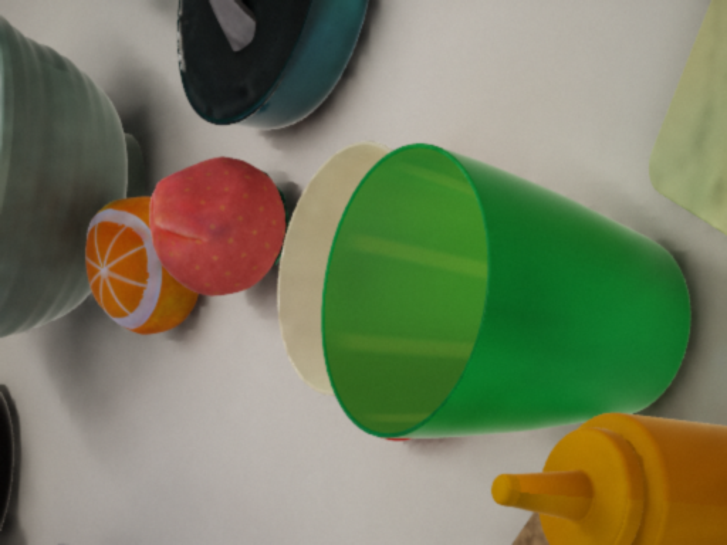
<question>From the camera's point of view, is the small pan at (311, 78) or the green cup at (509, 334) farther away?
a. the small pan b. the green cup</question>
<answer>a. the small pan</answer>
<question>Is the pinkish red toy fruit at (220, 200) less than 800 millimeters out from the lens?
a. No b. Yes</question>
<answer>b. Yes</answer>
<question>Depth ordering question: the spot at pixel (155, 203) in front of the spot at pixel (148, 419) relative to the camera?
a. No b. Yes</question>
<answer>b. Yes</answer>
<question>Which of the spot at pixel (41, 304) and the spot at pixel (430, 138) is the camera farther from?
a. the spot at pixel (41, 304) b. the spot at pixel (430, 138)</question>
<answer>a. the spot at pixel (41, 304)</answer>
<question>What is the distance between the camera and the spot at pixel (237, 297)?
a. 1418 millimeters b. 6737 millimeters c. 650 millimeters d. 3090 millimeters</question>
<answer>c. 650 millimeters</answer>
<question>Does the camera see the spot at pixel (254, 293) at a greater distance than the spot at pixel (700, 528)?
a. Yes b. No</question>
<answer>a. Yes</answer>
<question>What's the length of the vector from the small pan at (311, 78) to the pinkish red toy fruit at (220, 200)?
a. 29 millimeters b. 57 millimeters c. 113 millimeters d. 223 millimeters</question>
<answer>b. 57 millimeters</answer>
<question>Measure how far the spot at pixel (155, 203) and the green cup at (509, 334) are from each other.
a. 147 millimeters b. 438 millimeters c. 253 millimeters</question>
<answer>c. 253 millimeters</answer>
